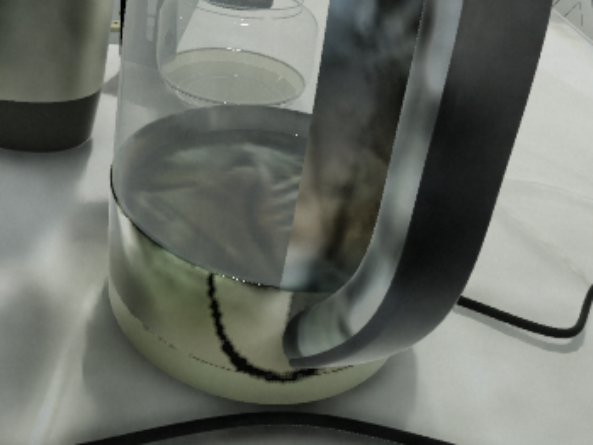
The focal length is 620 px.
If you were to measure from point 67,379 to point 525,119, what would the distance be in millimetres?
506

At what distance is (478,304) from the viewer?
33.5cm

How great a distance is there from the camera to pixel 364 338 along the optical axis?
173 millimetres

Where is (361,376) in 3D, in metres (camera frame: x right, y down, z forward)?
(0.031, 0.069, 0.278)

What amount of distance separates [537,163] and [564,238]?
0.111 metres

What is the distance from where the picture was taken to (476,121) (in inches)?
5.20

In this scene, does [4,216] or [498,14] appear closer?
[498,14]

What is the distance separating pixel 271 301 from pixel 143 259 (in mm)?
55

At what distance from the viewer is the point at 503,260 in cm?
38.6

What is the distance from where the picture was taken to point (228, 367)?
0.816 ft

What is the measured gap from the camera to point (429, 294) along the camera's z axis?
0.515 feet

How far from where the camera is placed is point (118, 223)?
25.1cm

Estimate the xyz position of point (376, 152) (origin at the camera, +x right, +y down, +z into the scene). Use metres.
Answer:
(0.026, -0.022, 0.198)

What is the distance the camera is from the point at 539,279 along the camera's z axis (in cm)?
37.7

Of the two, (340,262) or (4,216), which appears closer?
(340,262)

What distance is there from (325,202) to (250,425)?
0.101 m
